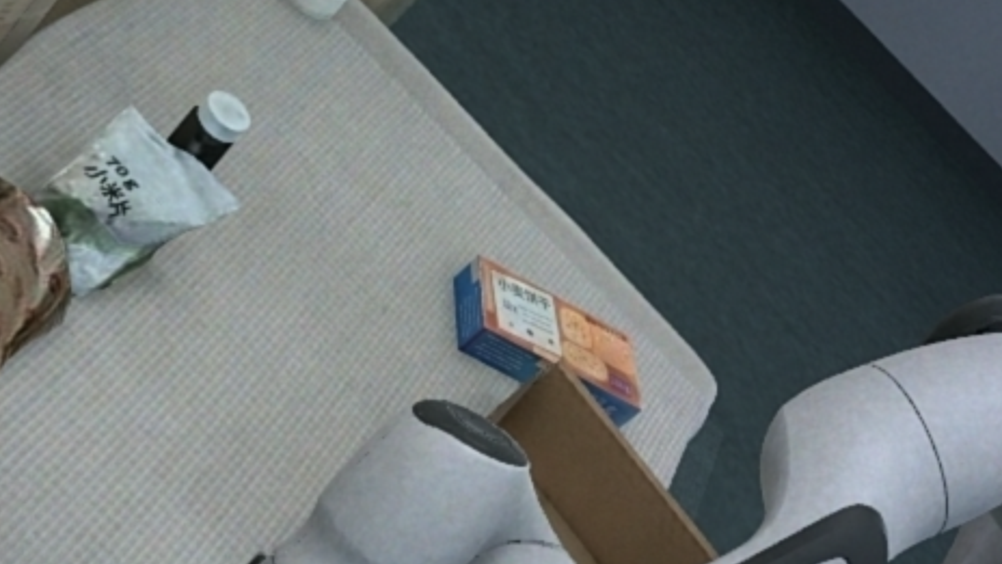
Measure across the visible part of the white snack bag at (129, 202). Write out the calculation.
Real span ≈ 10.1 cm
Endpoints: (93, 142), (157, 248)
Span in pixels = sqrt((157 - 93)^2 + (248 - 142)^2) = 124 px
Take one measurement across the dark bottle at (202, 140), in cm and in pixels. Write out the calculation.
Real span ≈ 4.2 cm
Endpoints: (181, 123), (222, 157)
Span in pixels = sqrt((222 - 181)^2 + (157 - 123)^2) = 53 px
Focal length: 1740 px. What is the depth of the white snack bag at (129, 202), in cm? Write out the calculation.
Depth = focal length * real span / span in pixels = 1740 * 10.1 / 124 = 141.7 cm
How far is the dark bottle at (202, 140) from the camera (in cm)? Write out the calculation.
Depth = focal length * real span / span in pixels = 1740 * 4.2 / 53 = 137.9 cm
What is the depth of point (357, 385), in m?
1.54
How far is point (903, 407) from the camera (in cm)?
101.0
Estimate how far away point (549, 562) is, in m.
0.96
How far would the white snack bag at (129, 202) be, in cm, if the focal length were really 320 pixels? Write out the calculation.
Depth = focal length * real span / span in pixels = 320 * 10.1 / 124 = 26.1 cm
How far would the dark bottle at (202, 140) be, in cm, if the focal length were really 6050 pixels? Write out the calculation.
Depth = focal length * real span / span in pixels = 6050 * 4.2 / 53 = 479.4 cm
